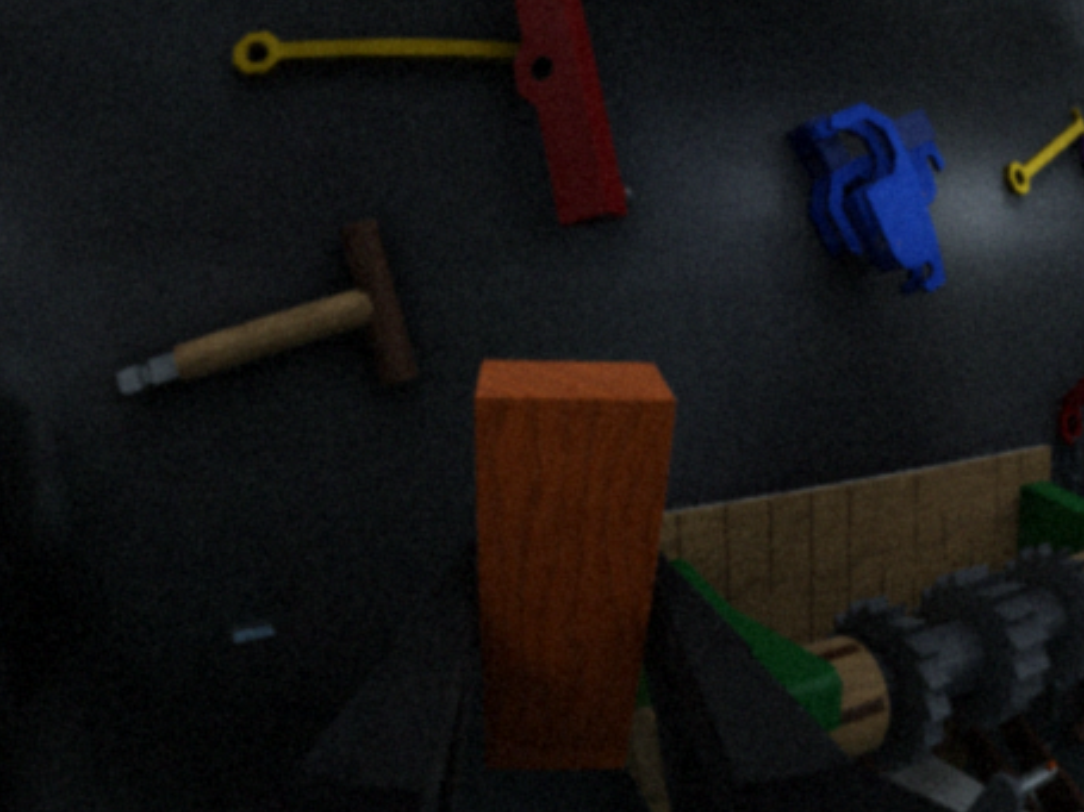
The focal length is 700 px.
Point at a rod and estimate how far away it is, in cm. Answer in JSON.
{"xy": [430, 53], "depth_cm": 25.9}
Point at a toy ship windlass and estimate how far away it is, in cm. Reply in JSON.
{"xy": [896, 691], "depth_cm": 20.6}
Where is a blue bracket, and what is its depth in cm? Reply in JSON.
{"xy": [846, 172], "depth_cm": 29.0}
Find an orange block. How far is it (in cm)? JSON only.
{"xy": [599, 425], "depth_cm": 10.4}
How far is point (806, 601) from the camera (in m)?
0.28
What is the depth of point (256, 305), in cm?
26.3
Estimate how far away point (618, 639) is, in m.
0.12
